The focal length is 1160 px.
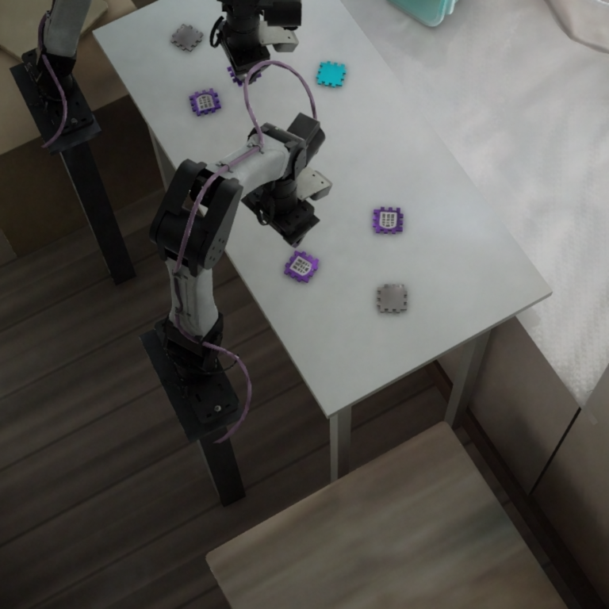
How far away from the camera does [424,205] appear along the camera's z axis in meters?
2.07

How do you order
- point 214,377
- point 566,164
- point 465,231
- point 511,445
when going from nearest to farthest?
point 214,377, point 465,231, point 566,164, point 511,445

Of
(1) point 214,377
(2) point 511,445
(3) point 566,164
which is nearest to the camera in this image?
(1) point 214,377

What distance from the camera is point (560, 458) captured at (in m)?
2.24

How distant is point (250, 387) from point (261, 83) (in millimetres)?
669

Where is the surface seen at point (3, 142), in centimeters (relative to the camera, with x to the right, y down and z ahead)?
(-65.4, -35.2, 252.2)

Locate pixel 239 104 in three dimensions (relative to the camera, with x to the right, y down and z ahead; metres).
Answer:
(-0.121, -0.373, 2.166)

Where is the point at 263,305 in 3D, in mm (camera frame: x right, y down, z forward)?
(-70, 2, 1997)

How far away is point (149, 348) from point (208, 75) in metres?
0.56

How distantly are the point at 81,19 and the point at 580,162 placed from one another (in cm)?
94.7

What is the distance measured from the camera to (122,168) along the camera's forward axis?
110.07 inches

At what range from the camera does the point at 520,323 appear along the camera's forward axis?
205.1 cm

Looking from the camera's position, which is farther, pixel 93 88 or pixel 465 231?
pixel 93 88

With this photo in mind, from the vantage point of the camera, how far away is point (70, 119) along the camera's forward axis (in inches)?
83.43

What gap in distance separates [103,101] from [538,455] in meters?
1.20

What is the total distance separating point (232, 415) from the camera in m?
1.91

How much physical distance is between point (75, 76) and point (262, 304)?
0.89 metres

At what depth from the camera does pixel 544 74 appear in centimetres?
226.1

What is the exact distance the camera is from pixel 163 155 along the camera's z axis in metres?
2.60

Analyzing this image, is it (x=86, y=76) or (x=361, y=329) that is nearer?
(x=361, y=329)

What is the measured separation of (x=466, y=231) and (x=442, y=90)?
14.01 inches

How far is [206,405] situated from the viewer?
74.32 inches

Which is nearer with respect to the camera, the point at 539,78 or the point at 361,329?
the point at 361,329
